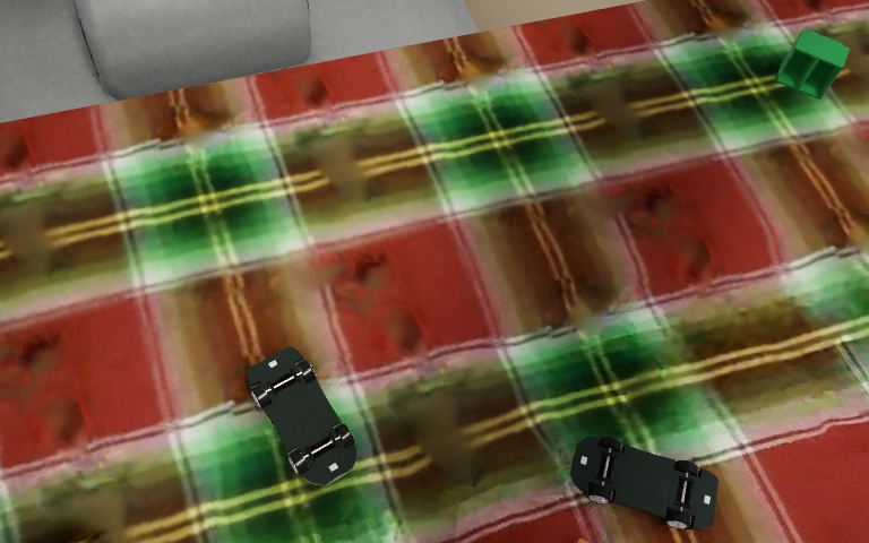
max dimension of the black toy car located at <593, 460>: 2.5 inches
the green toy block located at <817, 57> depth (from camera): 19.3 inches
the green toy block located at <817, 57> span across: 1.2 inches
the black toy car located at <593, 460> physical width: 1.0 inches
